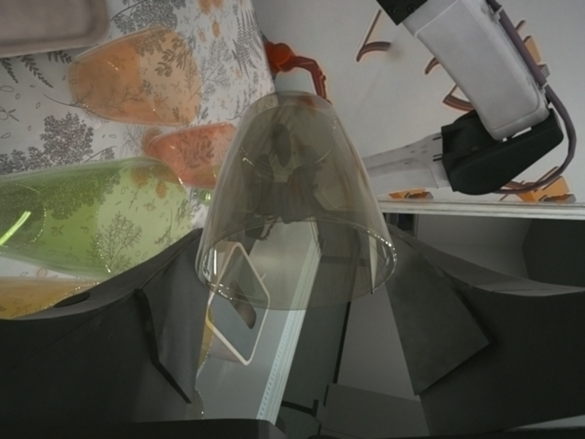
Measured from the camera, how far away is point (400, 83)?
0.721 m

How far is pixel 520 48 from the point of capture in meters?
0.319

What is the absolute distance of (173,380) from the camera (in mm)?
102

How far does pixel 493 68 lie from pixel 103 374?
0.385 meters

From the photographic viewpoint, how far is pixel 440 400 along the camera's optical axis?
0.100 meters

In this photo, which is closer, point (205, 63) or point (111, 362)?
point (111, 362)

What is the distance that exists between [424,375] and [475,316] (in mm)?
44

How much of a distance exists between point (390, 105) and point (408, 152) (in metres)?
0.350

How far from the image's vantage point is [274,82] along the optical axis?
0.797 metres

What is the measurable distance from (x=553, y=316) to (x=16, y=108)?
0.350 metres

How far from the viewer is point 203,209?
1.667 ft

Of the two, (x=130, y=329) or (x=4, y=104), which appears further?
(x=4, y=104)

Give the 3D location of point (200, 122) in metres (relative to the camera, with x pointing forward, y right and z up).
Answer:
(0.493, -0.134, 0.143)

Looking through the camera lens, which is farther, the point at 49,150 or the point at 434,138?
the point at 434,138

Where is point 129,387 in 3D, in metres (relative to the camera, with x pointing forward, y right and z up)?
(0.080, -0.039, -0.040)

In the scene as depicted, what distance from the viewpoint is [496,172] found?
39.6 centimetres

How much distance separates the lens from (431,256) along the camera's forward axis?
0.102 m
